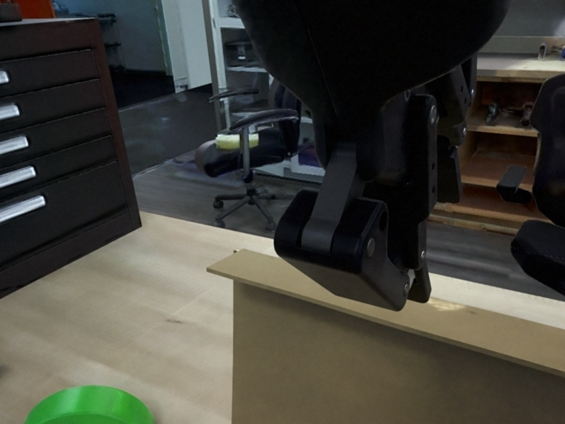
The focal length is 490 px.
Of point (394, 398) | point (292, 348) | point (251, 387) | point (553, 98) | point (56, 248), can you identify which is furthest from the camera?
point (553, 98)

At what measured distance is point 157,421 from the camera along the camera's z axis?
59.2 centimetres

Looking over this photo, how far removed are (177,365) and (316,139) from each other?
1.968 ft

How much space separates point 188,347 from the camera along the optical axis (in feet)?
2.323

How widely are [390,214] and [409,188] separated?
12mm

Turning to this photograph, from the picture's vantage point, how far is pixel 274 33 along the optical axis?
0.389ft

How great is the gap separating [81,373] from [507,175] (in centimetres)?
138.5

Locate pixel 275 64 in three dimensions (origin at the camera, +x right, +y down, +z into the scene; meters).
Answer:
(-0.002, -0.039, 0.130)

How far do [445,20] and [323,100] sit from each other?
3.6cm

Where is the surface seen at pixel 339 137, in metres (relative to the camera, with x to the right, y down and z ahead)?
(0.017, -0.021, 0.142)

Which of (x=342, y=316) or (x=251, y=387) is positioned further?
(x=251, y=387)

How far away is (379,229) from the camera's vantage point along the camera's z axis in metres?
0.136

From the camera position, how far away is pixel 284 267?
1.105 feet

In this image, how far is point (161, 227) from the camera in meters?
1.071

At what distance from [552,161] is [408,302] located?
62.40 inches

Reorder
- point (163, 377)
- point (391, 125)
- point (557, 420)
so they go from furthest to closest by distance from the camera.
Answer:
point (163, 377), point (557, 420), point (391, 125)

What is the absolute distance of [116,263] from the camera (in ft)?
3.094

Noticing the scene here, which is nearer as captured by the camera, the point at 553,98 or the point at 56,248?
the point at 56,248

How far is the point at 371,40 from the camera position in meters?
0.109

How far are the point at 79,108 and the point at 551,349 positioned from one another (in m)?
0.873

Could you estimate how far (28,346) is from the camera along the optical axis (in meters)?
0.739

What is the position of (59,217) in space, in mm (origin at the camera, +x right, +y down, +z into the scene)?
(-398, 9, 920)

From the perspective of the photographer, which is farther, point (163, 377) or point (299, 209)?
point (163, 377)
